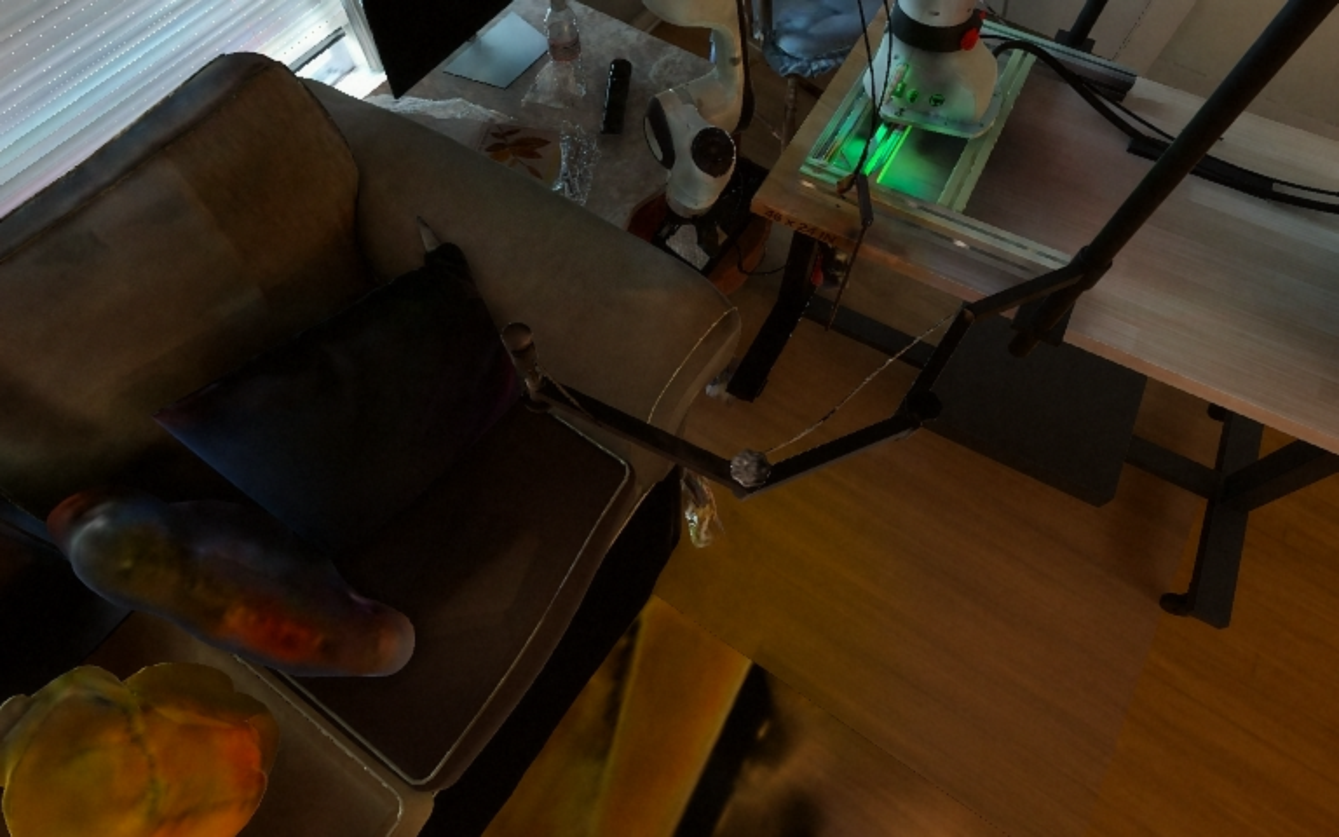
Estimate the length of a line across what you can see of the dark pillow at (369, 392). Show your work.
Physical size ≈ 42.3 cm
Edges: (240, 488), (486, 307)
Size in pixels = √((486 - 240)² + (488 - 307)²) = 305 px
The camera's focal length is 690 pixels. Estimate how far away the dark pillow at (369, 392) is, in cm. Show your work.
Distance = focal length · physical size / size in pixels = 690 · 42.3 / 305 = 95.7 cm
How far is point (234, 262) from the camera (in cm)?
99.5
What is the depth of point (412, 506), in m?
1.186
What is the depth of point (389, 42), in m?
1.197
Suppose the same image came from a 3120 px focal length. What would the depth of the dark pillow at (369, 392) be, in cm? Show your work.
Distance = focal length · physical size / size in pixels = 3120 · 42.3 / 305 = 432.7 cm
